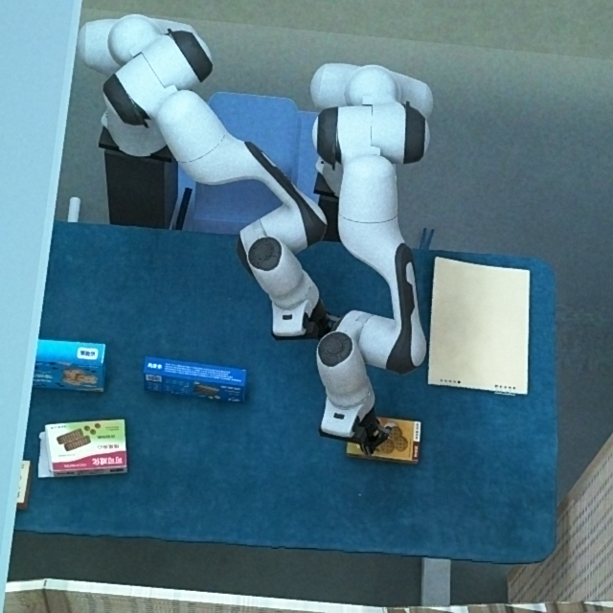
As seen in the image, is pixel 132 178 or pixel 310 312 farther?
pixel 132 178

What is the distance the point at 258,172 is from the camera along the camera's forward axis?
299.1cm

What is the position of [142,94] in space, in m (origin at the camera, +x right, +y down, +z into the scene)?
(-0.307, -0.397, 2.926)

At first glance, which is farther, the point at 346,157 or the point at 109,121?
the point at 109,121

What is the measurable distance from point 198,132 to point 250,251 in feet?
0.842

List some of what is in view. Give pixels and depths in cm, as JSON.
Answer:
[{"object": "cream rectangular panel", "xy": [471, 325], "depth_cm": 344.2}, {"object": "light blue cookie box", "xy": [65, 355], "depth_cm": 319.2}, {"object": "dark blue cookie box", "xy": [220, 384], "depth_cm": 324.5}]

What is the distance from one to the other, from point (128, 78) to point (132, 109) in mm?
59

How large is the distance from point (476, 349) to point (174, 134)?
0.901m

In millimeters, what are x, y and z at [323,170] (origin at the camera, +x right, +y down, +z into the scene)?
(38, -309, 3544)

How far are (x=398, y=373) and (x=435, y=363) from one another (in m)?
0.421

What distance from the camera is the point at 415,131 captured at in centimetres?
291.5

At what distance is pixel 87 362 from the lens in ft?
10.468

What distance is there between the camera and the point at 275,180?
3.012 m

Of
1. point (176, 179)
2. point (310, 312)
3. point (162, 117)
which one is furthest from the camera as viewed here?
point (176, 179)

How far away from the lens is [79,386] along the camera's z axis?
3295 millimetres

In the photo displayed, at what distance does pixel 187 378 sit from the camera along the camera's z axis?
10.621 ft

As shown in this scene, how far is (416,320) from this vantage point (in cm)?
297.3

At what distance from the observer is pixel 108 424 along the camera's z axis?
10.645 ft
